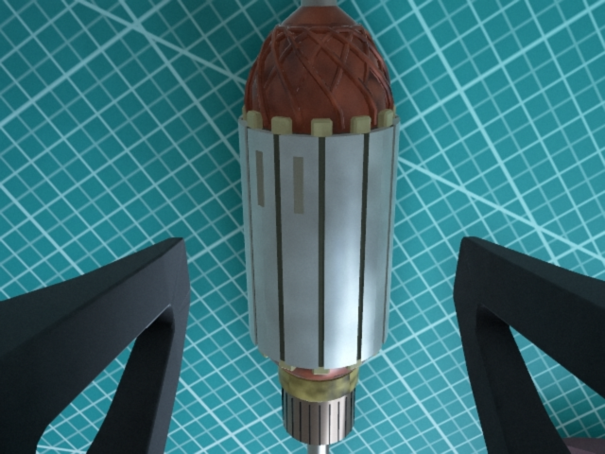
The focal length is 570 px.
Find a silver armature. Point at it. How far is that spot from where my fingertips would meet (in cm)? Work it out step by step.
Where the fingertips would meet: at (322, 265), depth: about 11.4 cm
Silver armature: at (322, 133), depth: about 9.9 cm
Forward = object depth - fingertip depth = 9.9 - 11.4 = -1.5 cm
Right of the fingertips: about -0.1 cm
Down from the fingertips: about -2.4 cm
Total distance = sqrt(forward^2 + right^2 + down^2) = sqrt((-1.5)^2 + (-0.1)^2 + (-2.4)^2) = 2.8 cm
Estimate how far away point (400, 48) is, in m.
0.122
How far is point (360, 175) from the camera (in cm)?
10.2
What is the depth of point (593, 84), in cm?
12.5
